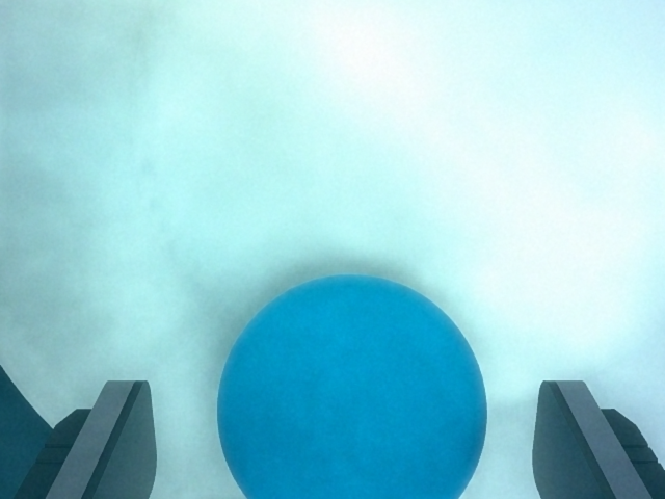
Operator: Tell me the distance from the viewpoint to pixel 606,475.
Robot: roughly 11.4 centimeters
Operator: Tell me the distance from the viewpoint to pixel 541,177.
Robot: roughly 15.7 centimeters
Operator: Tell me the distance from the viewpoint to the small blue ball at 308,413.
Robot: roughly 12.4 centimeters
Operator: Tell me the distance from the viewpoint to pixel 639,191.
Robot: roughly 15.8 centimeters
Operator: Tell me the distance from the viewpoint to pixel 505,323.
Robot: roughly 16.9 centimeters
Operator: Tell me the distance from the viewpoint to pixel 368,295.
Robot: roughly 13.6 centimeters
